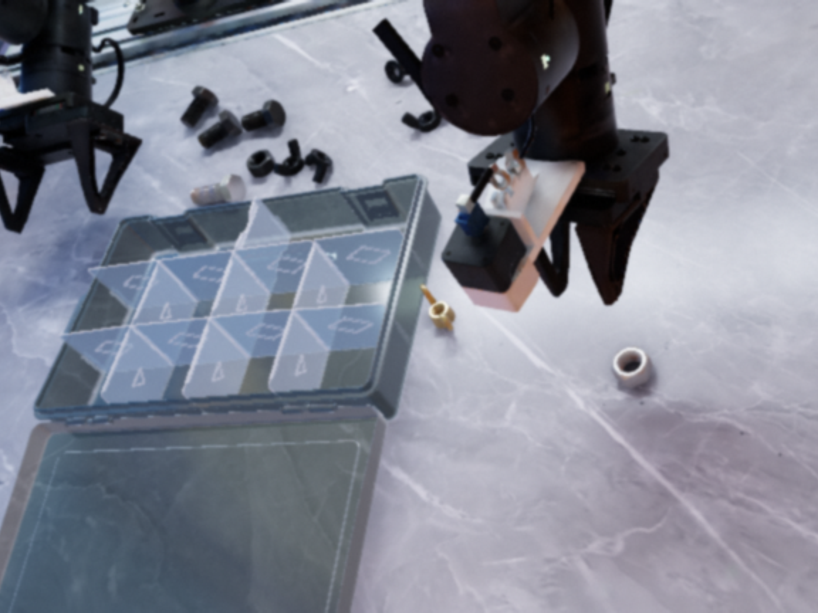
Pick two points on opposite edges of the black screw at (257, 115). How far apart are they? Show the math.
True span ≈ 4.3 cm
Edge pixels: (241, 118), (285, 112)
Span in pixels = √((285 - 241)² + (118 - 112)²) = 44 px
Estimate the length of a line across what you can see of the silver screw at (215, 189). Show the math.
True span ≈ 5.2 cm
Edge pixels: (191, 191), (245, 187)
Span in pixels = √((245 - 191)² + (191 - 187)²) = 54 px
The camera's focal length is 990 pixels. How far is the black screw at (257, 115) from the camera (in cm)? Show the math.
Depth = focal length · true span / span in pixels = 990 · 4.3 / 44 = 96.8 cm
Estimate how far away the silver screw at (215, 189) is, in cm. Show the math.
Depth = focal length · true span / span in pixels = 990 · 5.2 / 54 = 95.3 cm
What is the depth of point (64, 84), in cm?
88.5
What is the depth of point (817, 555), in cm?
54.6
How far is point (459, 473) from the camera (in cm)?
65.6
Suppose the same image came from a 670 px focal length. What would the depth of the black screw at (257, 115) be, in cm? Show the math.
Depth = focal length · true span / span in pixels = 670 · 4.3 / 44 = 65.5 cm
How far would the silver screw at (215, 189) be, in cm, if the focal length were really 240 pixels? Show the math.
Depth = focal length · true span / span in pixels = 240 · 5.2 / 54 = 23.1 cm
